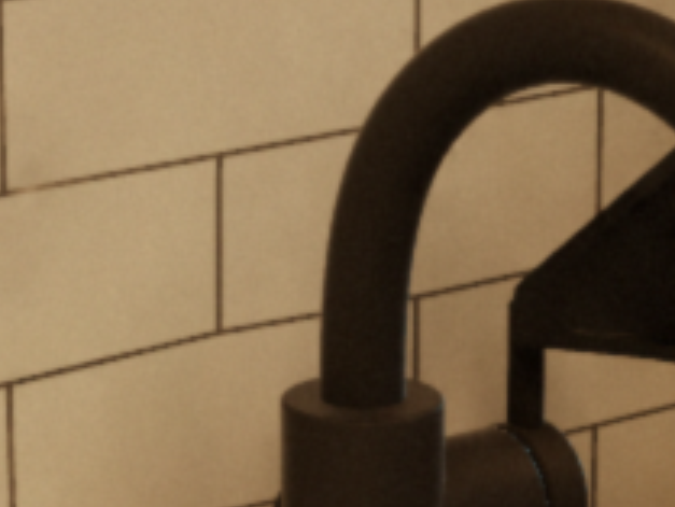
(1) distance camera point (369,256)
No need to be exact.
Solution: ~77 centimetres
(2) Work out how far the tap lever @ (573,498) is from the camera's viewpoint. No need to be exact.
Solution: ~81 centimetres
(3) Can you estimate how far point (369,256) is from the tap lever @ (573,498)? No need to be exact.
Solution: ~7 centimetres
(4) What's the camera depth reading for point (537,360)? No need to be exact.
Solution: ~81 centimetres
